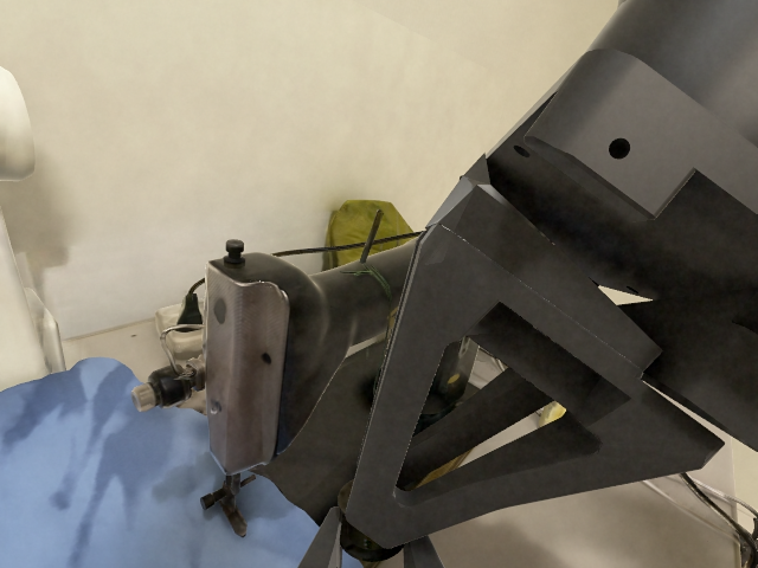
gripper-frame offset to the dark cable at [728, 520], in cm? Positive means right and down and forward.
[30.9, 19.0, 16.5]
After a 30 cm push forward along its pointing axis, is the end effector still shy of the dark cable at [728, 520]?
no
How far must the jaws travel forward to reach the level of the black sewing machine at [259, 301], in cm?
8.7
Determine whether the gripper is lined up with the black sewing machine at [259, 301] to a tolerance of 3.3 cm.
no
